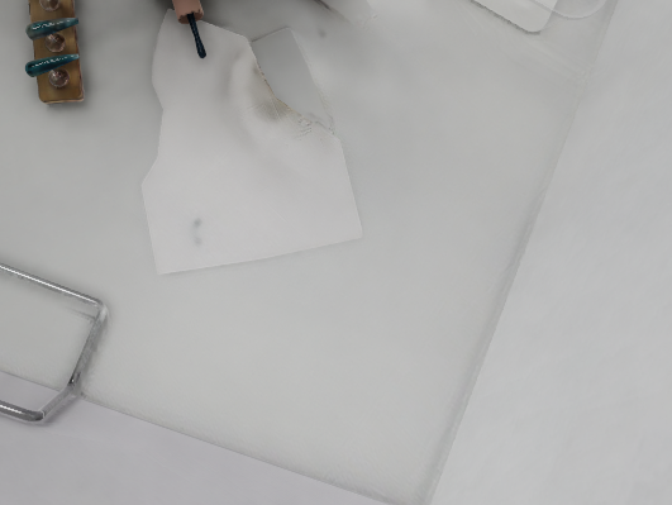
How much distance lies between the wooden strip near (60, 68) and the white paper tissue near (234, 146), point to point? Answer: 107 mm.
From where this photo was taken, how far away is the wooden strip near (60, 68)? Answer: 337 mm.
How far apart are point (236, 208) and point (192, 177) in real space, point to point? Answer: 31 mm.
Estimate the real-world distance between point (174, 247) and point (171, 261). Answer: 8 mm.
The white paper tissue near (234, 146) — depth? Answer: 367 mm.
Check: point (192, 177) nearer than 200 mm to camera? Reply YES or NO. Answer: NO.
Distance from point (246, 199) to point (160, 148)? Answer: 58 mm.
